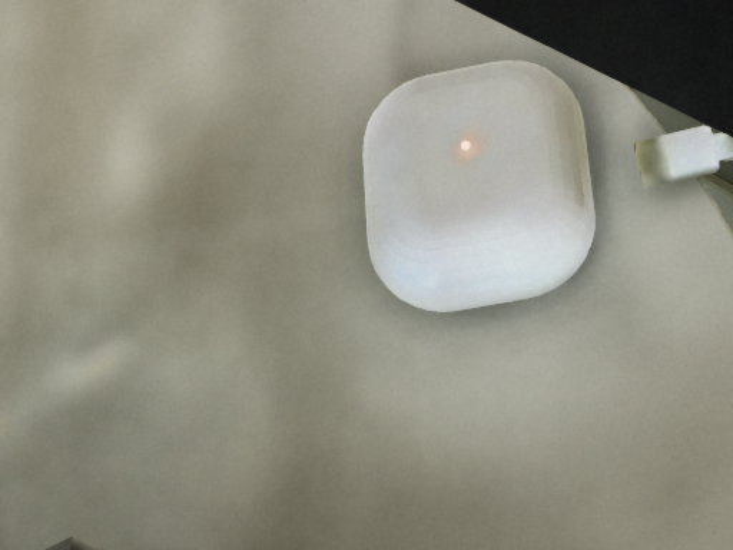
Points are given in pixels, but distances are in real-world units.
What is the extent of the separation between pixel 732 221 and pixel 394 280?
0.64 metres

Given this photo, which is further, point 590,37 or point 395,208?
point 395,208

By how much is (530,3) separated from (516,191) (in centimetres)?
39.2

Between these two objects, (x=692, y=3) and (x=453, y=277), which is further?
(x=453, y=277)

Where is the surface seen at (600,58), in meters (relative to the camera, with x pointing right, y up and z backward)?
(0.002, 0.002, -0.020)

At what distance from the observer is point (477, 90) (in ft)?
1.40

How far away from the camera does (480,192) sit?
0.41 m

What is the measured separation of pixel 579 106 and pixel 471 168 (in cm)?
2.8

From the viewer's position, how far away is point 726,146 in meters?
0.42

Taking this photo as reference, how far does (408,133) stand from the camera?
1.393 ft

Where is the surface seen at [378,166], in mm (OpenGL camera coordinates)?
(2, 22, -424)

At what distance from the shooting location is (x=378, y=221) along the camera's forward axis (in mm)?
418

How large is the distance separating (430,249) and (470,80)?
0.04m

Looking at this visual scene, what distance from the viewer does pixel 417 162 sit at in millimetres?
421

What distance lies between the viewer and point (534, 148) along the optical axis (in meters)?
0.41

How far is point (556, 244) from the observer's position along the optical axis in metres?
0.41
